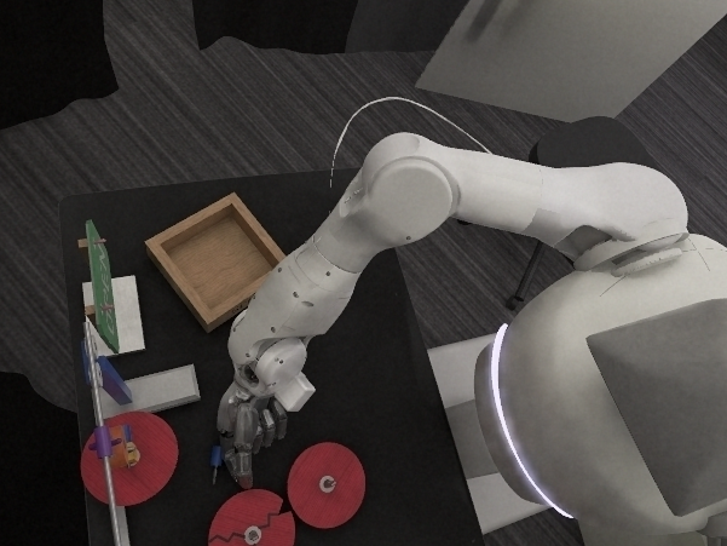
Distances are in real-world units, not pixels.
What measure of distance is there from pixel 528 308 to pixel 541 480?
0.727 ft

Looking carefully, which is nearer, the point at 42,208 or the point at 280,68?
the point at 42,208

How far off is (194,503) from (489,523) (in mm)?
921

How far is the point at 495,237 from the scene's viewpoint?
2.092 meters

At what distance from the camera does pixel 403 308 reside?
106.0 centimetres

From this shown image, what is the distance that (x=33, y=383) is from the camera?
152.2 centimetres

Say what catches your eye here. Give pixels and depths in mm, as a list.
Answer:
- red disc [335,465]: 878 mm
- crate [236,258]: 1000 mm
- cracked platter [236,542]: 806 mm
- sign [103,281]: 783 mm

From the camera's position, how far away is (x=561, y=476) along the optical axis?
650mm

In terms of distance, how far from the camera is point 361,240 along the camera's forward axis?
65.5 cm

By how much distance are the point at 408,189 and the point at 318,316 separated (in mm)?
221

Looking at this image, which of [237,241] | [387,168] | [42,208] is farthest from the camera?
[42,208]

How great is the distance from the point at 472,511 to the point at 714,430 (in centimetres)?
62.4

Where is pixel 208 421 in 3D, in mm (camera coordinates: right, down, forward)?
(-251, 241, 899)

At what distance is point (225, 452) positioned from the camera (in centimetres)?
86.1

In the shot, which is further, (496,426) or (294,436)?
(294,436)

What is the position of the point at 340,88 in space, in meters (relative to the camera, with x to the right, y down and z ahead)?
(-0.091, -0.745, 2.159)

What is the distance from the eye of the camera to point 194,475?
86.7cm

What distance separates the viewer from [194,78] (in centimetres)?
200.0
